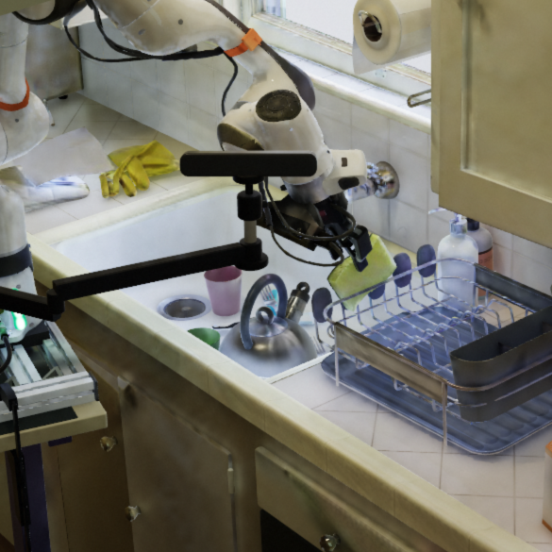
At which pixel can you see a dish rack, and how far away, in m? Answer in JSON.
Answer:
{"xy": [456, 361], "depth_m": 2.396}

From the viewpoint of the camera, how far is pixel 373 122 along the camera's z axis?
305.9 cm

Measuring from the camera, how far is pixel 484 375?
2.391m

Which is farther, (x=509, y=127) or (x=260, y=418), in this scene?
(x=260, y=418)

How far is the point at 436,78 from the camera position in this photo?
2404mm

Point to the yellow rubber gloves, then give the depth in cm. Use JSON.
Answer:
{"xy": [142, 163], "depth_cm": 343.0}

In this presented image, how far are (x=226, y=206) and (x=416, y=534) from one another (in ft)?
4.050

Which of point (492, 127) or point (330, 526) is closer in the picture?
point (492, 127)

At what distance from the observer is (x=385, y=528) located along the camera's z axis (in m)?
2.435

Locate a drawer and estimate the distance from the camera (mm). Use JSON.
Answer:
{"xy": [309, 510], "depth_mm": 2566}

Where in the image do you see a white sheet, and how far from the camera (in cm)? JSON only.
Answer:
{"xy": [53, 158], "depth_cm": 349.6}

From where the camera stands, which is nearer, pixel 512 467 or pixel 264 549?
pixel 512 467

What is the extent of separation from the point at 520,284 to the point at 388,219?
48.5 centimetres

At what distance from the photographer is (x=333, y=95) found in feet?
10.282

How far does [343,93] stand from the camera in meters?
3.112

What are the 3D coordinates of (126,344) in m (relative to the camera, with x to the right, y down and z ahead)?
(-0.270, 0.125, 2.929)

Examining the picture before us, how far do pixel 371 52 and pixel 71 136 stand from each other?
50.73 inches

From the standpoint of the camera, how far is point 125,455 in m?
3.059

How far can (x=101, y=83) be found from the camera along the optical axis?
383.3cm

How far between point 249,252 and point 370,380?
62.5cm

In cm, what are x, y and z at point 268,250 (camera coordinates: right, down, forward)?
(-1.6, -5.4, 340.3)

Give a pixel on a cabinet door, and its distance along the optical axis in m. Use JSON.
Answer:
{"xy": [169, 495], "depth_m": 2.964}
